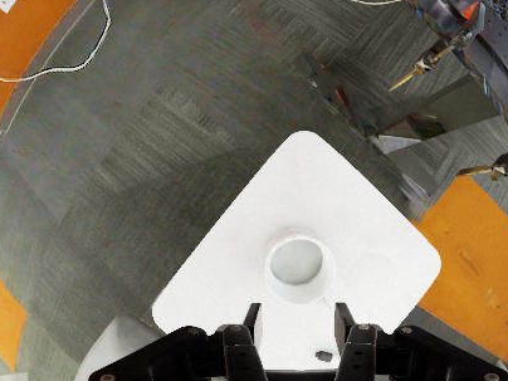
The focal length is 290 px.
### In the left-right direction, how far is the point at (284, 296) from the fingers?
1.7cm left, roughly.

### What direction, left or right, puts the gripper in line with the point at (312, 195)?
right

### If we only count the gripper's forward direction, how far is the point at (284, 296) from the fingertips?
Estimated 20.5cm.

